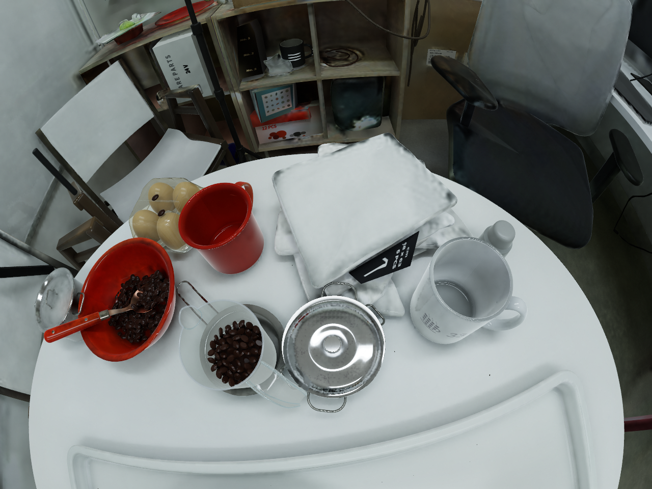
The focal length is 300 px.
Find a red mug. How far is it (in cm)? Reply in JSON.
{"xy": [214, 236], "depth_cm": 39.3}
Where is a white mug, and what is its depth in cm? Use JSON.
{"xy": [471, 264], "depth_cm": 28.8}
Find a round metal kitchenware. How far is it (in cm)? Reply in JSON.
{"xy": [49, 303], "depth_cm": 28.6}
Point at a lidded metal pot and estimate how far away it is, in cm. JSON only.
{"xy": [314, 354], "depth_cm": 26.2}
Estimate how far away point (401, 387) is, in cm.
28.5
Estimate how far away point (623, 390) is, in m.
0.726
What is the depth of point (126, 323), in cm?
33.0
